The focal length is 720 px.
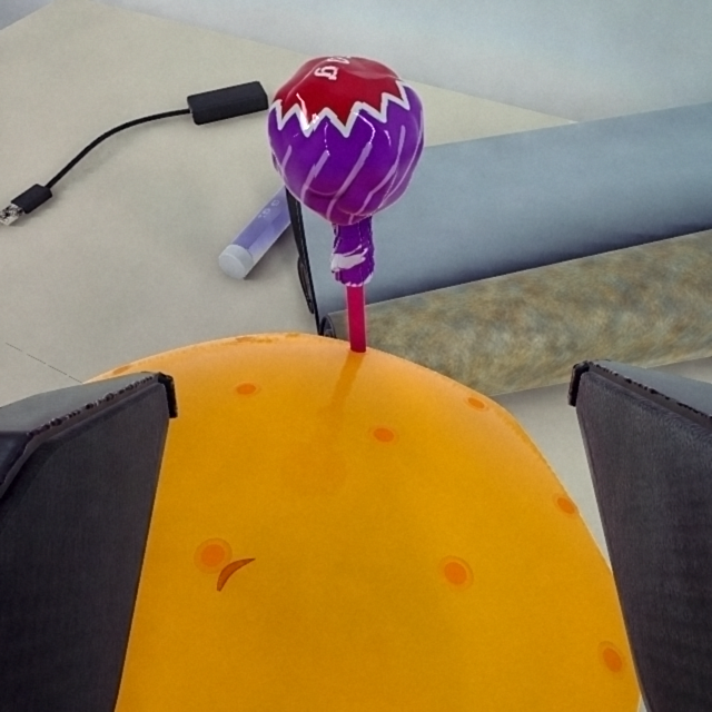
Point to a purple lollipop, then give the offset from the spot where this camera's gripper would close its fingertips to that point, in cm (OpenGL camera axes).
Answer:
[365, 119], offset (0.1, 4.3, -3.5)

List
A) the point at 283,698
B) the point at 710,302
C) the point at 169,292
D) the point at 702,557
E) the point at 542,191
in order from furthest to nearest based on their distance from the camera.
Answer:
the point at 169,292 > the point at 542,191 > the point at 710,302 > the point at 283,698 > the point at 702,557

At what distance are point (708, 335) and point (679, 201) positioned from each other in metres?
0.095

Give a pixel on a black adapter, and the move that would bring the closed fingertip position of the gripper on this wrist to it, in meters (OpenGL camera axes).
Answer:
(226,104), offset (-0.109, 0.216, -0.520)

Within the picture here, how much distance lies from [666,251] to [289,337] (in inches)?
11.58

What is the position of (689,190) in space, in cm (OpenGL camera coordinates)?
(20.0, 9.9, -43.1)

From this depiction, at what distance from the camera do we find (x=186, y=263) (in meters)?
0.493

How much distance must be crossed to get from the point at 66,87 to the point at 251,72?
16.9cm

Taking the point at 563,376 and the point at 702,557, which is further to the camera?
the point at 563,376

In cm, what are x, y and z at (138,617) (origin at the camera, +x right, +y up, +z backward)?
(-3.3, -4.0, -10.9)

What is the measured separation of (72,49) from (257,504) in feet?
2.338

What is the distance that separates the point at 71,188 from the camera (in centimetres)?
55.3

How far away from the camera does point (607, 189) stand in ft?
1.381

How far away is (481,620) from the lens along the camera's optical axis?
0.377 ft

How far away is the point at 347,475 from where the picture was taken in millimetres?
127

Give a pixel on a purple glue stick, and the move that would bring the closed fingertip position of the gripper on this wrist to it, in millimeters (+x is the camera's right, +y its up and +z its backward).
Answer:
(264, 223), offset (-63, 96, -408)

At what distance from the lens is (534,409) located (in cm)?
40.4

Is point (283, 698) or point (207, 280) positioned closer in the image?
point (283, 698)

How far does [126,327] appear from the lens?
1.493 feet

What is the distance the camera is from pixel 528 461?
14.8 cm
